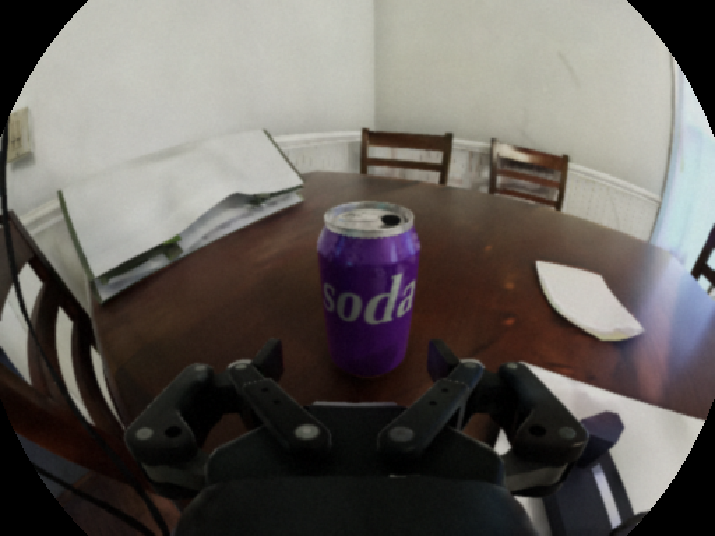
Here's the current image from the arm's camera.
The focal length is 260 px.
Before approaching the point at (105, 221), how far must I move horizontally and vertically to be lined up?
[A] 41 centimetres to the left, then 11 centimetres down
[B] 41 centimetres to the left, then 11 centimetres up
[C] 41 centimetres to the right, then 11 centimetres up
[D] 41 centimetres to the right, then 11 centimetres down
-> [B]
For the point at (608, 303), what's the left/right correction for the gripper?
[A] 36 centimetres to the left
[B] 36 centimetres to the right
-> [B]
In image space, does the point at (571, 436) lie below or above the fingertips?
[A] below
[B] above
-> [A]
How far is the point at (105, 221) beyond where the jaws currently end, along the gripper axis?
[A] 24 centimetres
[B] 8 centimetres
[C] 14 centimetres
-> [C]
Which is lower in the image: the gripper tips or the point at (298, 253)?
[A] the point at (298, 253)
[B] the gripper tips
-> [B]
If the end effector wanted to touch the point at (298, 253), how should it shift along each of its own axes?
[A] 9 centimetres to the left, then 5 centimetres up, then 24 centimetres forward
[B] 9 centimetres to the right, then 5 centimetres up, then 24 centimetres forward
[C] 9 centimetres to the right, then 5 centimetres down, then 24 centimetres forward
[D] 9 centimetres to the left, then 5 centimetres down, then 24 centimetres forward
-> [A]
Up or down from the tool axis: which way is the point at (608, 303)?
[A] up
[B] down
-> [B]
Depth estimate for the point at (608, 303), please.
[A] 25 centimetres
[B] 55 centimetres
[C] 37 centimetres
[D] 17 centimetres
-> [A]
